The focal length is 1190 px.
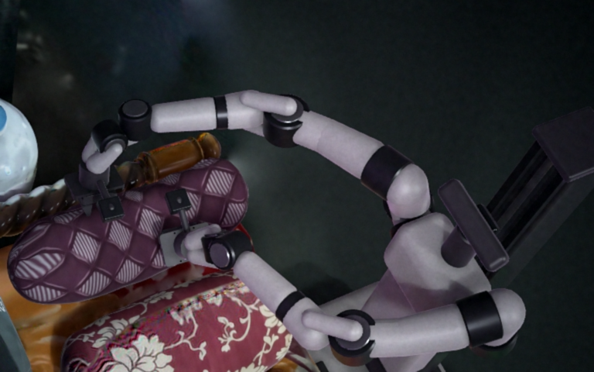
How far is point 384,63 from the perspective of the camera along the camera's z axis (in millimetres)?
3615

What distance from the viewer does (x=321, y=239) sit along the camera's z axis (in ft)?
10.625

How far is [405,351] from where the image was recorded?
2.071 meters

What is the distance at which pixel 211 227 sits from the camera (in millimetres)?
2238

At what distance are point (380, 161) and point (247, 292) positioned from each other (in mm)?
424

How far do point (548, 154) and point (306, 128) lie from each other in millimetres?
474

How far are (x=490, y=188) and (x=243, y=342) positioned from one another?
1327 millimetres

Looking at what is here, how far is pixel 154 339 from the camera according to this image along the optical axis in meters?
2.300

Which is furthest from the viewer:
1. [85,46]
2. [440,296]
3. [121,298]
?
[85,46]

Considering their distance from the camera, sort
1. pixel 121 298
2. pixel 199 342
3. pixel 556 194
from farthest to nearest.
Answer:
1. pixel 121 298
2. pixel 199 342
3. pixel 556 194

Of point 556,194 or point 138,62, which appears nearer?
point 556,194

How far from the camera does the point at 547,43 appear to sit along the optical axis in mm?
3823

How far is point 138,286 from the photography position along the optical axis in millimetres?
2549

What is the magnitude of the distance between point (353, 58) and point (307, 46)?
146mm

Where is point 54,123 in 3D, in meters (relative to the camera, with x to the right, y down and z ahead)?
(-0.655, -0.168, 3.219)

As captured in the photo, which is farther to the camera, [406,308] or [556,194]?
[406,308]

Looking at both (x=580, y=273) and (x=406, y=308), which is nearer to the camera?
(x=406, y=308)

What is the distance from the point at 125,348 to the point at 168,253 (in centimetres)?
19.9

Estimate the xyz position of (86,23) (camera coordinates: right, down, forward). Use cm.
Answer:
(-60.4, -46.4, 341.7)

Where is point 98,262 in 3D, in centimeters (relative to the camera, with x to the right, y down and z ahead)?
(-38.6, 14.8, 231.9)

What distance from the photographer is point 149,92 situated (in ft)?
10.983

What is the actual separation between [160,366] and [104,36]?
4.562ft

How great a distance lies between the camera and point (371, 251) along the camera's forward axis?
3.257m
